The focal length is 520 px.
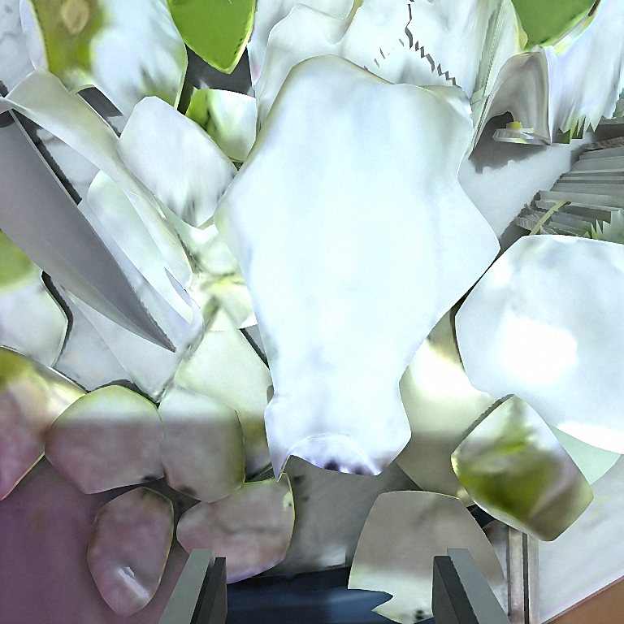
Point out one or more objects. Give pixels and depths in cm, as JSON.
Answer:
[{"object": "knife", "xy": [59, 236], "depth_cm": 16.1}, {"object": "round vegetable peel", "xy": [101, 444], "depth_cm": 18.1}]

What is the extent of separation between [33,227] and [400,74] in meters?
0.118

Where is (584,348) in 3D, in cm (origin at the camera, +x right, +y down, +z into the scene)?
(7.2, 1.0, 13.6)

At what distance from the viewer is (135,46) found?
0.127 metres

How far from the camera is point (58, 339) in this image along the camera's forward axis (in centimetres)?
17.8

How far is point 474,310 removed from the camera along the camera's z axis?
0.455 ft

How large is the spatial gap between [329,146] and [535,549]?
0.169 meters

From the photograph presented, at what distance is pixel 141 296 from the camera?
167 mm

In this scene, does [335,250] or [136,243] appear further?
[136,243]

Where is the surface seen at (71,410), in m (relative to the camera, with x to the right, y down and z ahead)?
(-0.083, 0.034, 0.179)

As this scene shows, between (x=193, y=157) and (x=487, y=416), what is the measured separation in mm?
109

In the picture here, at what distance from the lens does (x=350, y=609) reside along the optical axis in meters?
0.190

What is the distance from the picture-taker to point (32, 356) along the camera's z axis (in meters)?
0.181

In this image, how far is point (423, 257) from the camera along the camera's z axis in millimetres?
129

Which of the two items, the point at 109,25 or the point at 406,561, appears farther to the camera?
the point at 406,561

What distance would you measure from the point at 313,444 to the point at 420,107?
85mm

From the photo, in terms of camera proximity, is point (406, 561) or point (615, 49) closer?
point (615, 49)

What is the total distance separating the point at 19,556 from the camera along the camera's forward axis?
0.685ft
